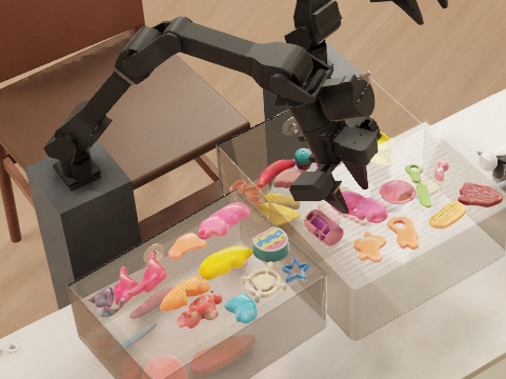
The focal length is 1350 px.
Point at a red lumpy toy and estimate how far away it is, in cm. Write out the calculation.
Position in the image: (205, 307)
Edges: (176, 320), (221, 301)
Size in pixels = √((221 - 176)² + (320 - 301)²) = 49 px
Actual size ≈ 7.2 cm
Distance from the camera = focal length · actual size / size in pixels = 1350 · 7.2 / 49 = 198.4 cm
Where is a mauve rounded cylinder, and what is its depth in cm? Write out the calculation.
Position in the image: (320, 230)
Edges: (307, 215), (339, 241)
Size in pixels = √((339 - 307)² + (241 - 215)²) = 41 px
Actual size ≈ 6.6 cm
Distance from the camera = focal length · actual size / size in pixels = 1350 · 6.6 / 41 = 217.3 cm
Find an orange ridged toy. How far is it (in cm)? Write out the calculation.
Position in the image: (180, 293)
Edges: (161, 308), (204, 280)
Size in pixels = √((204 - 161)² + (308 - 280)²) = 51 px
Actual size ≈ 7.8 cm
Distance from the camera = focal length · actual size / size in pixels = 1350 · 7.8 / 51 = 206.5 cm
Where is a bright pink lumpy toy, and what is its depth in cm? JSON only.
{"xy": [379, 212], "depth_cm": 212.5}
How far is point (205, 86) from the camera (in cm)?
285.0
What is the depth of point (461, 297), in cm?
218.1
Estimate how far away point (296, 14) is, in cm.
248.1
